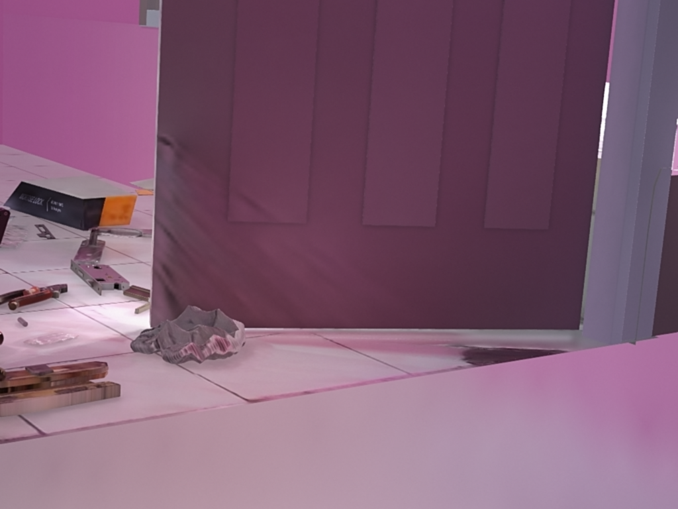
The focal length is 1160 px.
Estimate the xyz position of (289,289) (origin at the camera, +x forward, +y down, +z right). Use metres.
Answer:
(1.980, 0.060, -0.084)

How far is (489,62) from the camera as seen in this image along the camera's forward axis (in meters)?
1.976

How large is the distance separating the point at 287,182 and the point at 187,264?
21.6 cm

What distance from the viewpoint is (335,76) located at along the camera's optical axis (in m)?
1.923

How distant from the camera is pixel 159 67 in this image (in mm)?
1858

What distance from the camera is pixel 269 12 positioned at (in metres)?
1.876

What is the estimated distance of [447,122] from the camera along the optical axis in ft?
6.501

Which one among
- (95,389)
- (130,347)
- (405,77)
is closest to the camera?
(95,389)

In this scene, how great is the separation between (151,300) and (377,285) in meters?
0.388

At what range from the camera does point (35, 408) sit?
59.96 inches

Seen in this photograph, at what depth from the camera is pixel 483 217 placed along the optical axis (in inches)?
79.93

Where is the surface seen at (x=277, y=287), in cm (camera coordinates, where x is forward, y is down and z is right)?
(197.5, 5.7, -10.4)

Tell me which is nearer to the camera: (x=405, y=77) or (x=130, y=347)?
(x=130, y=347)

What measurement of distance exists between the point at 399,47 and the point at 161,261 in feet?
1.744

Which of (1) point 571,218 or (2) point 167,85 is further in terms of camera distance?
(1) point 571,218

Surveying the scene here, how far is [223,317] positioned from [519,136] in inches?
23.61

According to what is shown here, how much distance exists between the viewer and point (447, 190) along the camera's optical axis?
78.99 inches
